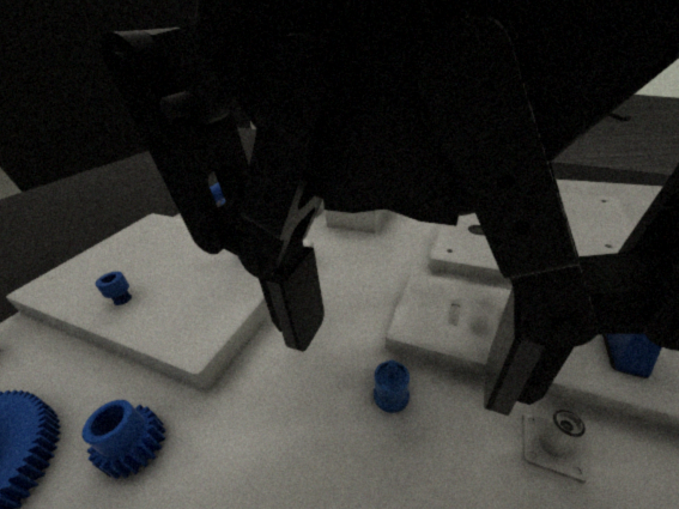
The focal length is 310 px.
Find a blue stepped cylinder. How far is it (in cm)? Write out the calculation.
Position in the image: (386, 374)
Edges: (374, 386), (408, 386)
Apparent size = 408 - 374 = 34 px
Actual size ~ 1.2 cm
Depth = focal length * actual size / apparent size = 310 * 1.2 / 34 = 10.9 cm
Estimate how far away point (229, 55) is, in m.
0.063
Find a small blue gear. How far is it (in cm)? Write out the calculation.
Position in the image: (128, 446)
Edges: (95, 410), (147, 462)
Apparent size = sqrt((147 - 95)**2 + (462 - 410)**2) = 74 px
Actual size ~ 2.6 cm
Depth = focal length * actual size / apparent size = 310 * 2.6 / 74 = 10.9 cm
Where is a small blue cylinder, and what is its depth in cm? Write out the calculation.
Position in the image: (117, 286)
Edges: (106, 273), (122, 304)
Apparent size = sqrt((122 - 106)**2 + (304 - 273)**2) = 35 px
Actual size ~ 1.8 cm
Depth = focal length * actual size / apparent size = 310 * 1.8 / 35 = 15.9 cm
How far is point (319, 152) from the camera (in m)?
0.068
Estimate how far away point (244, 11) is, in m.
0.057
